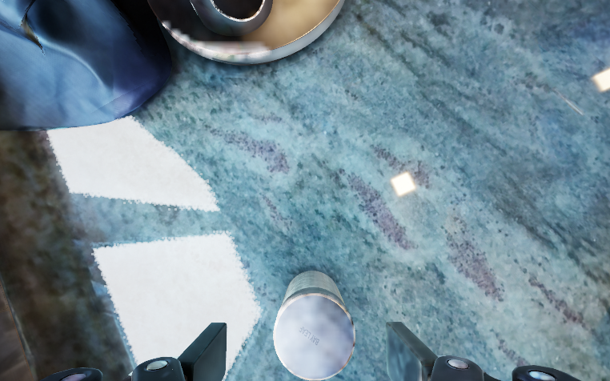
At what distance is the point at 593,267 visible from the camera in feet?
0.780

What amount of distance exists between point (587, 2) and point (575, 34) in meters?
0.037

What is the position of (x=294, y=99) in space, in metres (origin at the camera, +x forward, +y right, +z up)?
(0.261, -0.009, 0.085)

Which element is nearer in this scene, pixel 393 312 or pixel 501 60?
pixel 393 312

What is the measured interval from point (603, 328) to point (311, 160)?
0.918 feet

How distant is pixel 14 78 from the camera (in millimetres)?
255

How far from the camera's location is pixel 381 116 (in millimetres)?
258

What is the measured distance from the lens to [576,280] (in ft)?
0.777

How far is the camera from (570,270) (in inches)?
9.37

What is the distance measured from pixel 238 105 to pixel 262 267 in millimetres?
151

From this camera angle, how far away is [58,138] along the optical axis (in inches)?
10.28

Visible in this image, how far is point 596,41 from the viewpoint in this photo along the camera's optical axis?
0.262 m

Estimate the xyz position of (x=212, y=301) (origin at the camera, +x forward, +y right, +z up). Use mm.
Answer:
(241, -80, -96)

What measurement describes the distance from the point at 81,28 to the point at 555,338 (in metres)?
0.477

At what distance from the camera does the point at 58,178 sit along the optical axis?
0.256 metres

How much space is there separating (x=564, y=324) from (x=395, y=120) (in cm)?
22.1

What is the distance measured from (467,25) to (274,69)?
188 millimetres

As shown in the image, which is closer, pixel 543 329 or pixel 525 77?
pixel 543 329

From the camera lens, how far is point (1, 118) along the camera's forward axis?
10.26 inches

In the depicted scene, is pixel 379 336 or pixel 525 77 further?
pixel 525 77

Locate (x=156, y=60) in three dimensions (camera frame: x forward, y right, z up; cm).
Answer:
(25.8, -13.7, 12.0)
